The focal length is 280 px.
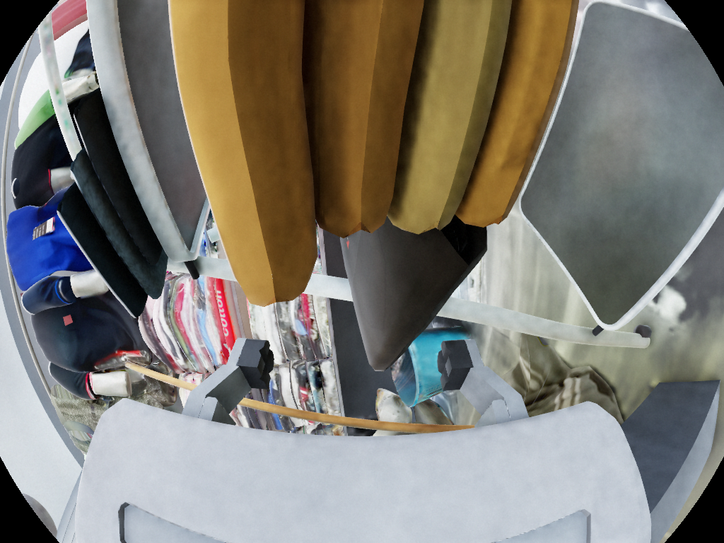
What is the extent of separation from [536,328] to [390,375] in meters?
1.132

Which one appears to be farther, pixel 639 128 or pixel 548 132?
pixel 548 132

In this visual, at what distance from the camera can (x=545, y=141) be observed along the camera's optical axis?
1.064 ft

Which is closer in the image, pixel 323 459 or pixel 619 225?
pixel 323 459

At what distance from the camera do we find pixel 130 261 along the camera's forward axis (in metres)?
0.218

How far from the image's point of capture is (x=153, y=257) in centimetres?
24.7

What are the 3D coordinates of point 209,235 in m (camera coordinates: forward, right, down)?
(0.344, -0.209, -0.050)

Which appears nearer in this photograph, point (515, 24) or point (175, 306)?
point (515, 24)

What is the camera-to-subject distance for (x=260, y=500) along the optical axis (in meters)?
0.054

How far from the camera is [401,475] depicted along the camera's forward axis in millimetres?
62

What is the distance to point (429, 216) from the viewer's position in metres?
0.079

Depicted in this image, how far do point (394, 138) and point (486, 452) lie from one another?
0.089 m

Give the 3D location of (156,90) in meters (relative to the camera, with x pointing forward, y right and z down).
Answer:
(0.194, -0.215, -0.189)

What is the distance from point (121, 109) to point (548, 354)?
2.928 ft

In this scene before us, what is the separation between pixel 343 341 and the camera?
125.2 cm

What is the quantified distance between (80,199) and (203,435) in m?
0.240

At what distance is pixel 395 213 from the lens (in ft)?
0.276
